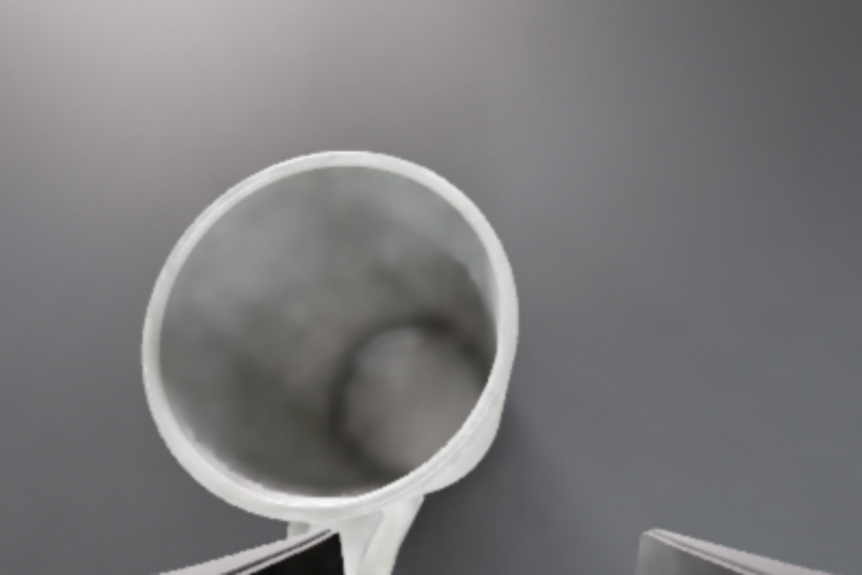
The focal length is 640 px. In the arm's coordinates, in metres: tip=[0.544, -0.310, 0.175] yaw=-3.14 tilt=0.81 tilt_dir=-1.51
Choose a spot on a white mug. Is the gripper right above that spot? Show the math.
White mug: at (292, 310)
Going straight down, the gripper lands at: (509, 526)
Gap right in the picture ~ -0.067 m
Gap up in the picture ~ 0.065 m
Picture right, in the arm's axes = (cos(yaw), sin(yaw)) = (cos(-3.14), sin(-3.14)) = (-1.000, -0.002)
Picture up, in the arm's axes = (-sin(yaw), cos(yaw)) = (0.002, -1.000)
Move = gap right * picture right + gap up * picture up = -0.067 * (-1.000, -0.002) + 0.065 * (0.002, -1.000) = (0.067, -0.065) m
New position = tip + move = (0.544, -0.310) + (0.067, -0.065) = (0.611, -0.375) m
Length of the move = sqrt(0.067**2 + (-0.065)**2) = 0.093 m
Lined up (within 0.02 m)? 0.093 >= 0.02, so no
